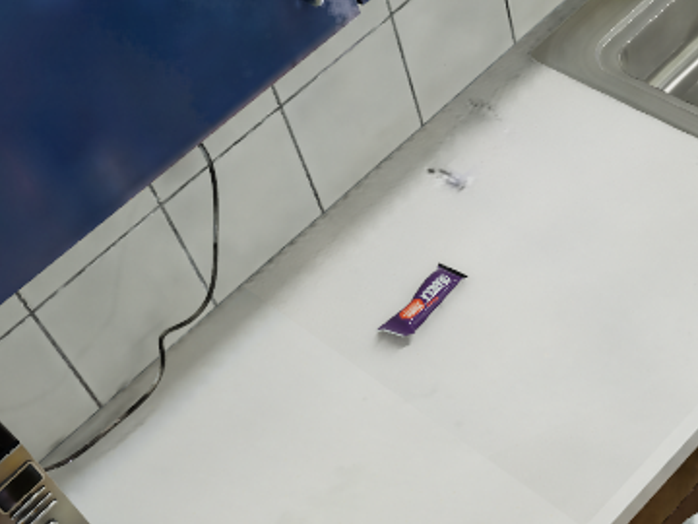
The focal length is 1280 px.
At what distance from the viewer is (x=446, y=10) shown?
5.892 ft

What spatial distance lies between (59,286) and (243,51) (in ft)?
1.869

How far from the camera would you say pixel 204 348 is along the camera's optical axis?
5.586 ft

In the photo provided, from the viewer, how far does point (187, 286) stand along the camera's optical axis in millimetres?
1687

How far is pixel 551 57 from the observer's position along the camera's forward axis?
1894 mm

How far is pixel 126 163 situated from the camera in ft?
3.423

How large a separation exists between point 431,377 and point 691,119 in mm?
526

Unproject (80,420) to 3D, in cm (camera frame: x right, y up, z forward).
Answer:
(-34.3, -20.3, 166.1)

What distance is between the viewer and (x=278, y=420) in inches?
62.79

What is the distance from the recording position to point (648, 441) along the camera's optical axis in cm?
143.8

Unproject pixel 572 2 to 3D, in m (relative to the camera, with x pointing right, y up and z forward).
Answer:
(0.342, 0.392, 1.968)

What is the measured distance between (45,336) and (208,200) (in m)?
0.263

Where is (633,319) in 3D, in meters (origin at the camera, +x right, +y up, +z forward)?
(0.350, -0.070, 1.556)

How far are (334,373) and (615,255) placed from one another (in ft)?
1.281

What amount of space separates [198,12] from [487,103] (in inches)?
35.50

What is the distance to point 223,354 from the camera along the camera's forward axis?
1.688m

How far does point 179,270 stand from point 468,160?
43.7 centimetres

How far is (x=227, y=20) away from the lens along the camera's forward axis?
3.444ft
